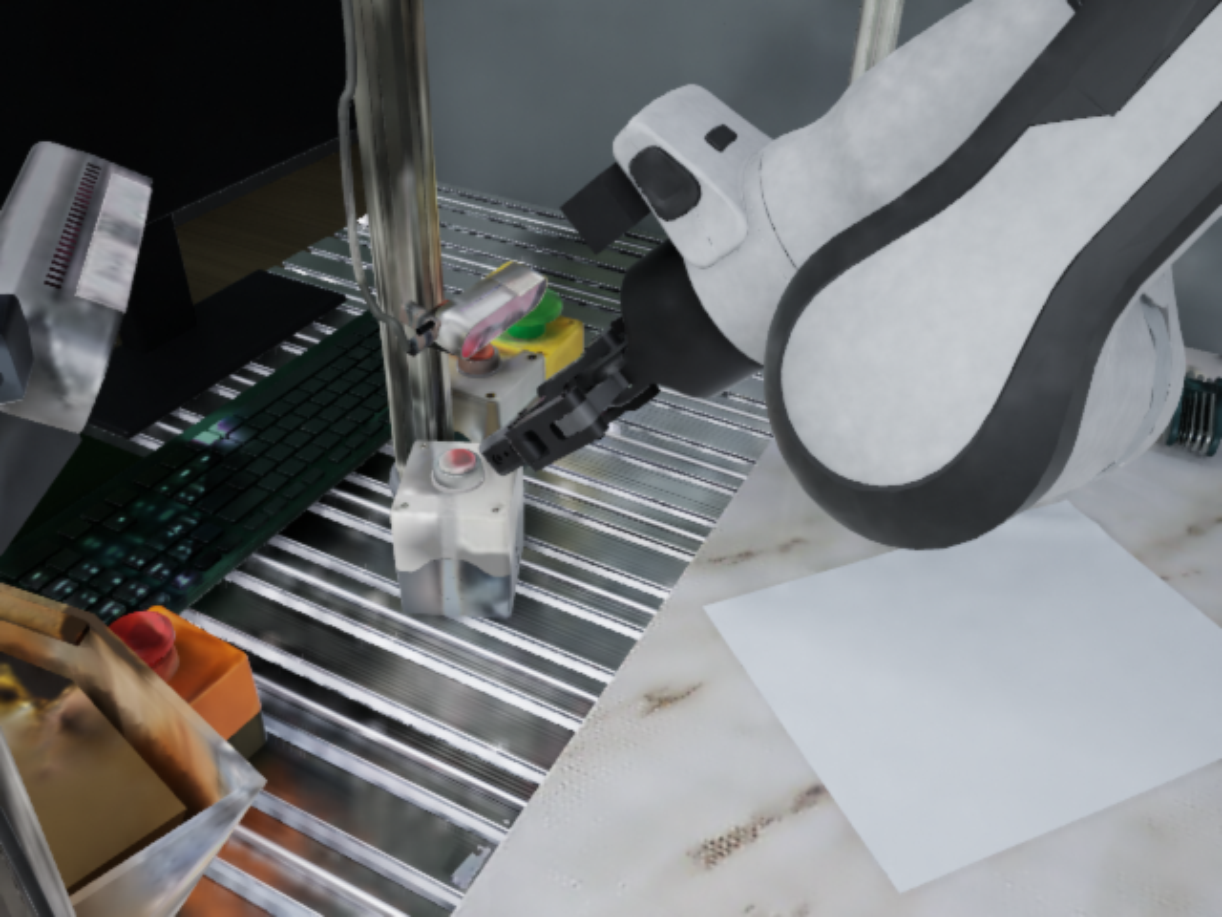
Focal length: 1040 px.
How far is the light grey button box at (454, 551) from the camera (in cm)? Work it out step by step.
Real size ≈ 10.6 cm
Opposite edges: (451, 615), (461, 443)
Size in the image = sqrt((461 - 451)^2 + (615 - 443)^2) = 172 px
Distance from the camera = focal length * real size / size in the image = 1040 * 10.6 / 172 = 64.1 cm
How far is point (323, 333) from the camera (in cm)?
92.4
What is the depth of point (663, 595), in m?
0.682
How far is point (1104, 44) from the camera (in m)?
0.266
